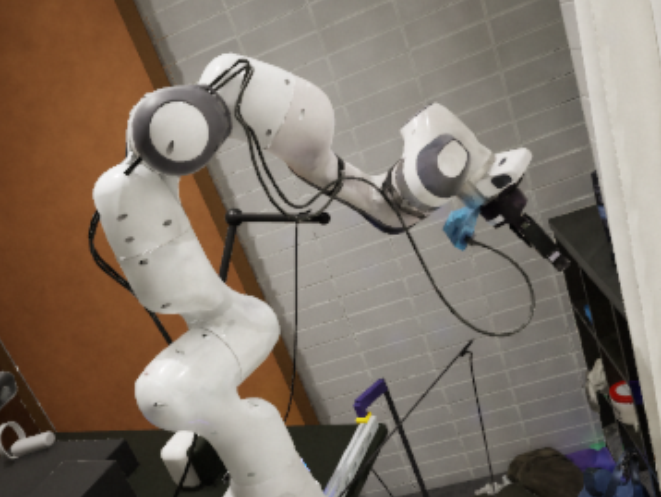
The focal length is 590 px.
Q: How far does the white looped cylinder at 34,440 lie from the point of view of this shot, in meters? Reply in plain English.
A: The camera is separated from the white looped cylinder at 34,440 by 1.40 meters.
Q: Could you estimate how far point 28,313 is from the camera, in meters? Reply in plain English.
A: Point 28,313 sits 1.97 meters from the camera.
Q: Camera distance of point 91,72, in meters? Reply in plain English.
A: Point 91,72 sits 1.70 meters from the camera.
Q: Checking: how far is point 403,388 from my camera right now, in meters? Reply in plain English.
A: The range from the camera to point 403,388 is 2.12 meters.
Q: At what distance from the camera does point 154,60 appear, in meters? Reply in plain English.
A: In this image, the depth of point 154,60 is roughly 1.67 meters.
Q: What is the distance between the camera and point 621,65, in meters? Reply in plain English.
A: In camera coordinates, point 621,65 has a depth of 0.78 meters.
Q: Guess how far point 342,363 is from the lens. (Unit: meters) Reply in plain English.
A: Point 342,363 appears at a camera distance of 2.10 meters.
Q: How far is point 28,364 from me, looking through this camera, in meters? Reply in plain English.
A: Point 28,364 appears at a camera distance of 2.04 meters.
